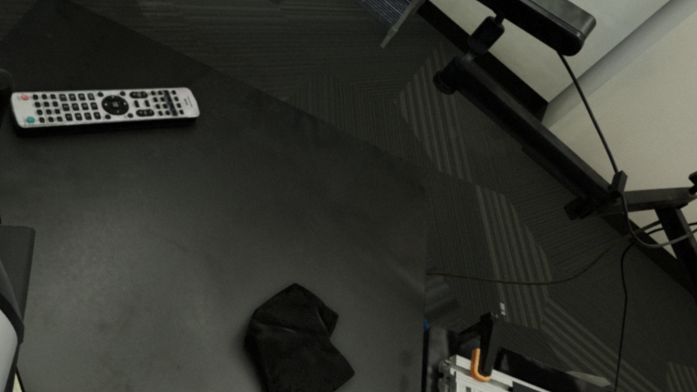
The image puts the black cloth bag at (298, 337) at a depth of 56.4 cm.
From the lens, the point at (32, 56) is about 61.7 cm away.
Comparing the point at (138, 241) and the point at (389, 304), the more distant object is the point at (389, 304).
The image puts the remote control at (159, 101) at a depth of 64.3 cm.
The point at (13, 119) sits 55.3 cm from the camera.
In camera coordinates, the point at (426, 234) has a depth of 77.7 cm.
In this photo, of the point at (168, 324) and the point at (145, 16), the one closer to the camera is the point at (168, 324).
